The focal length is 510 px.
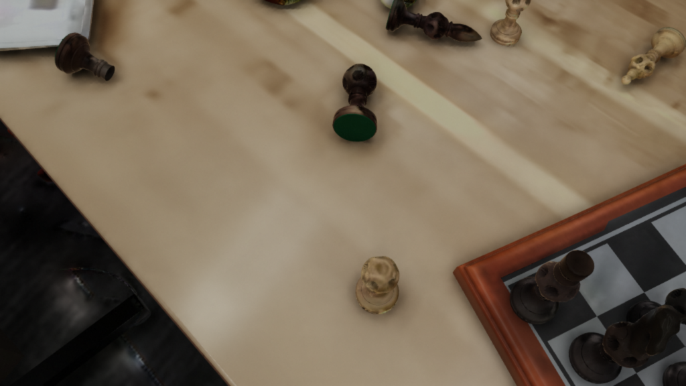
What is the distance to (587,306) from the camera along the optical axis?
0.341m

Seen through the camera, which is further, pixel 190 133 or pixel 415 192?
pixel 190 133

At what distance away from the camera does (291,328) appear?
354 mm

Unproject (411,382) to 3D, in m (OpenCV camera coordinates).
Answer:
(0.046, 0.126, 0.337)

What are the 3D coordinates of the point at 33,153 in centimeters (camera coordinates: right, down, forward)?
(-25.8, -3.3, 42.2)

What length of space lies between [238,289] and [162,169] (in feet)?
0.408

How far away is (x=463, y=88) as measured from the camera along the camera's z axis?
0.453m

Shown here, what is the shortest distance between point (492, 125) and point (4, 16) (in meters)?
0.475

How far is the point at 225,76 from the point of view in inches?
18.09

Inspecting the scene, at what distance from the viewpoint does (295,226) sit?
0.390m

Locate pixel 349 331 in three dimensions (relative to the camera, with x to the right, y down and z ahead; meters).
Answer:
(0.004, 0.096, 0.353)

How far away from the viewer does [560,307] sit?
0.340 metres

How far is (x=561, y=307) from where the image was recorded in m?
0.341

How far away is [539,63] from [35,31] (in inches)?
18.74

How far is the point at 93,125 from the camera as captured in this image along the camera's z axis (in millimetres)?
435

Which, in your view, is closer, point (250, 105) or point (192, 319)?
point (192, 319)

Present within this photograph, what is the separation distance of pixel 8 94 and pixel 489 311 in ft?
1.456

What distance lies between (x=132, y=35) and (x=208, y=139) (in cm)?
14.8

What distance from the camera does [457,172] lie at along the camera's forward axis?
41.2 centimetres

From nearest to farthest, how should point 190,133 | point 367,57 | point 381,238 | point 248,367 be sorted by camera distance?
point 248,367 → point 381,238 → point 190,133 → point 367,57

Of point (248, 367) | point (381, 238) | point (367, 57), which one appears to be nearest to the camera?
point (248, 367)

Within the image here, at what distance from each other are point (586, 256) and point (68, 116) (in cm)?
41.7

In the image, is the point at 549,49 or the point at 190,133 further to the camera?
the point at 549,49
